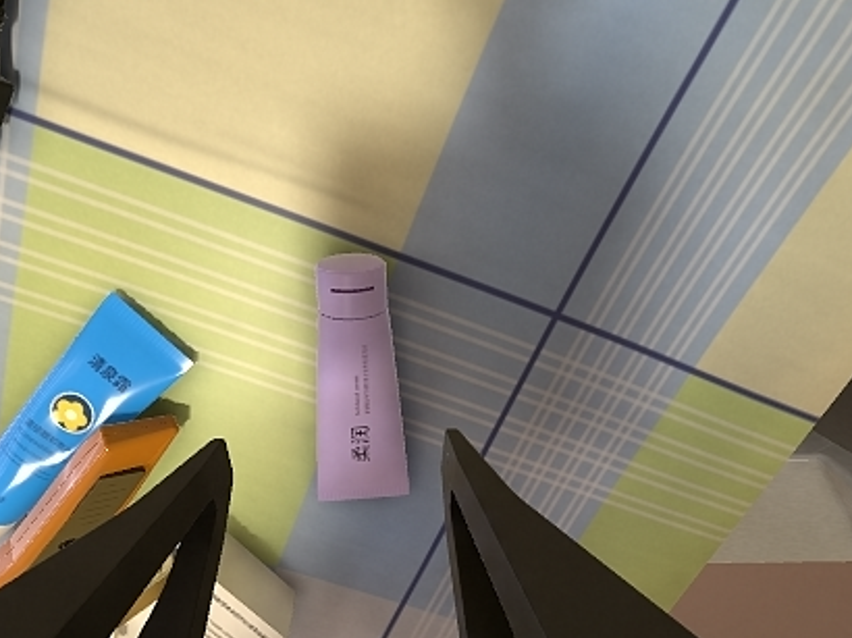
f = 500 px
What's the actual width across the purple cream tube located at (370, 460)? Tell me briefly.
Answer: 3 centimetres, roughly.
